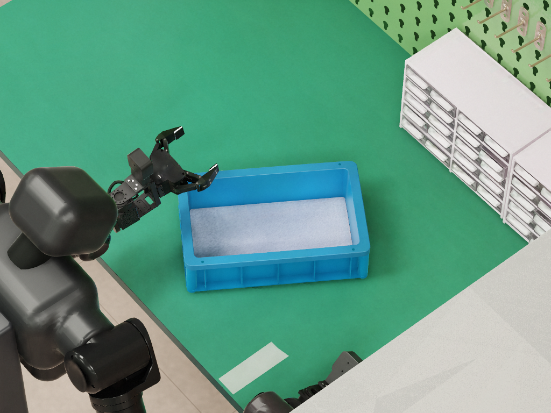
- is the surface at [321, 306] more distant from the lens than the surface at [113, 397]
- Yes
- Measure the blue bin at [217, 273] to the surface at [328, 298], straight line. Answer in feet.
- The blue bin at [217, 273] and the surface at [328, 298] sit about 0.8 feet from each other.
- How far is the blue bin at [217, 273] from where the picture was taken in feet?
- From where the picture was taken, the blue bin at [217, 273] is about 14.2 feet away.
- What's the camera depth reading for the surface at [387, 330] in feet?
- Seen from the camera, the surface at [387, 330] lies at a depth of 14.0 feet.
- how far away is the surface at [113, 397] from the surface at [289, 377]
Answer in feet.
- Straight-line distance, the surface at [289, 377] to the surface at [113, 397]: 2.2 feet.
